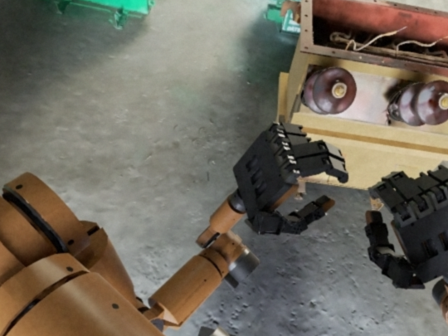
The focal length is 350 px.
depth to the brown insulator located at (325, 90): 104 centimeters
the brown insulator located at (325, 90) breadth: 18 centimeters
